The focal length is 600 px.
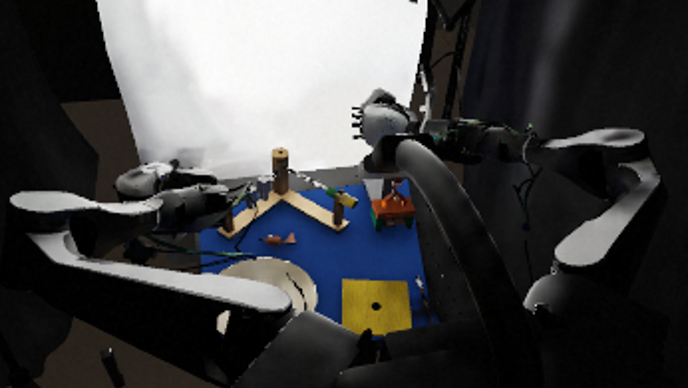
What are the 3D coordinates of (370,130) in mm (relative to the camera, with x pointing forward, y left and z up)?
(1131, -51, 121)

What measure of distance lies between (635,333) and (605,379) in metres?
0.062

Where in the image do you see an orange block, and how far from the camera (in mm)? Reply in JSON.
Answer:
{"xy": [386, 217], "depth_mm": 1208}

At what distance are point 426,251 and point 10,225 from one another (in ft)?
2.566

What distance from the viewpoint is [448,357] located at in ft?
1.538

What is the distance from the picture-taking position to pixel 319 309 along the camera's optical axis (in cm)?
108.6

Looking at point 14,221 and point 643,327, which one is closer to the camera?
point 643,327

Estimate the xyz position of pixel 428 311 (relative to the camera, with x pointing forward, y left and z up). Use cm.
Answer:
(108.0, -15.3, -21.2)

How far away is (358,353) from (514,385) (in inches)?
5.69

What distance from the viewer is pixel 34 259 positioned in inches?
23.32

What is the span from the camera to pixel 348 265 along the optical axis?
117.0 cm

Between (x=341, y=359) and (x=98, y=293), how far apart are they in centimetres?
24.1

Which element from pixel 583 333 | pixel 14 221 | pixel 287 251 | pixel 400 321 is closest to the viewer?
pixel 583 333

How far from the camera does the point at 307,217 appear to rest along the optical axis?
126.7 cm

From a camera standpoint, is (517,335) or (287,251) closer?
(517,335)

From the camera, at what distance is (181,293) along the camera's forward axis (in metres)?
0.558

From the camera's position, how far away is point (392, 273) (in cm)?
116.0

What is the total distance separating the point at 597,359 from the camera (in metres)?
0.473
